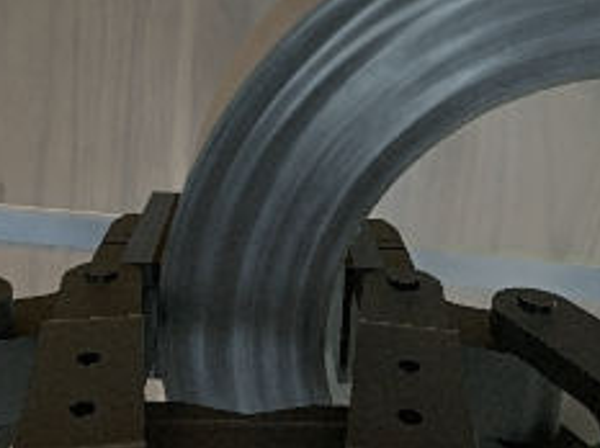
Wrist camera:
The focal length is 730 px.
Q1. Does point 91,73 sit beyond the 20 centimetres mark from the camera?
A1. Yep

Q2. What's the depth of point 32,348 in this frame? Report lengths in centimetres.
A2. 10.4 centimetres

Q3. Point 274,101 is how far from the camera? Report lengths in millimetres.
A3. 100 millimetres

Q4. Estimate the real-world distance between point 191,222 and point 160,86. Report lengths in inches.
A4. 8.8 inches

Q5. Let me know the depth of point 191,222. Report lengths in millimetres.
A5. 107 millimetres

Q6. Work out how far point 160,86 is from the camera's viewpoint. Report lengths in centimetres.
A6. 31.8 centimetres

